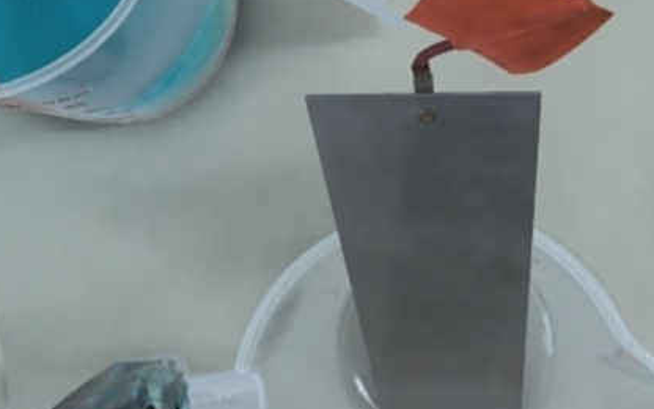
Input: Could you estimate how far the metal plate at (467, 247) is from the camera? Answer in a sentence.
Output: That's 17.6 centimeters.
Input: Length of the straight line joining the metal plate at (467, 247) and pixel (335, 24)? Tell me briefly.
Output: Roughly 12.0 centimeters.
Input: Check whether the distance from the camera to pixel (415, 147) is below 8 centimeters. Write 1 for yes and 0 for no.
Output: 0
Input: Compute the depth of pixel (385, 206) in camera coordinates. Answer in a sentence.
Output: It's about 16.7 centimeters away.
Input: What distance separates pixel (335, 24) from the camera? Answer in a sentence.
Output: It's about 26.7 centimeters away.
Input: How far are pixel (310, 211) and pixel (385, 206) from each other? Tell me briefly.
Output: 10.3 centimeters or so.
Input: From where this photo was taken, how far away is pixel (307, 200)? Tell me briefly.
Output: Roughly 26.9 centimeters from the viewpoint.
